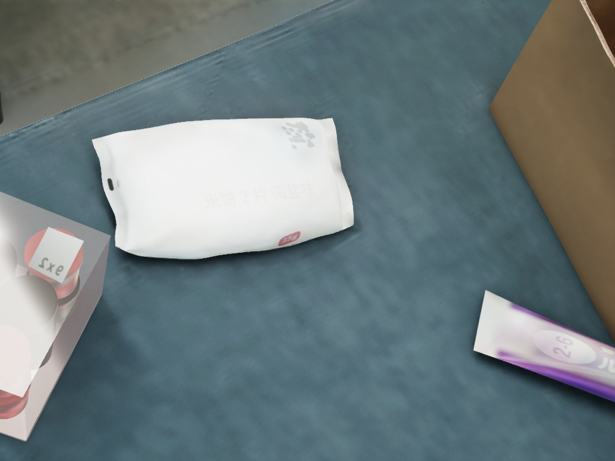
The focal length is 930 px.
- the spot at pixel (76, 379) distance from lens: 23 inches
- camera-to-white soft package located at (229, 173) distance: 25 inches
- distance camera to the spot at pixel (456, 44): 31 inches
